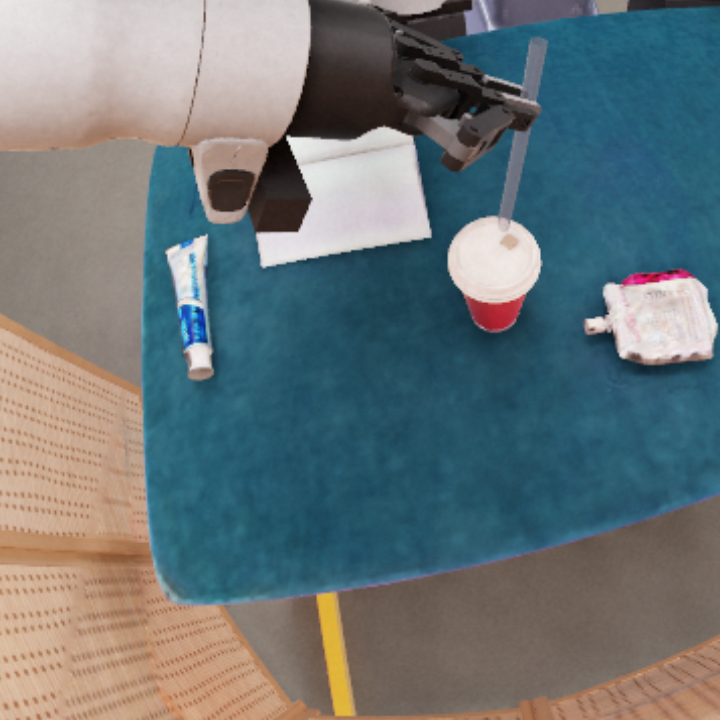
### Compute the depth of the white lid at [487, 255] in camera coordinates.
445 mm

### Compute the depth of the surface at [541, 214] in camera coordinates.
577 mm

### Compute the depth of the surface at [434, 521] in camera coordinates.
499 mm

### Compute the depth of the surface at [489, 545] in camera coordinates.
480 mm

### Compute the depth of the surface at [676, 35] in camera coordinates.
625 mm

### Compute the depth of the surface at [285, 224] in camera coordinates.
276 mm

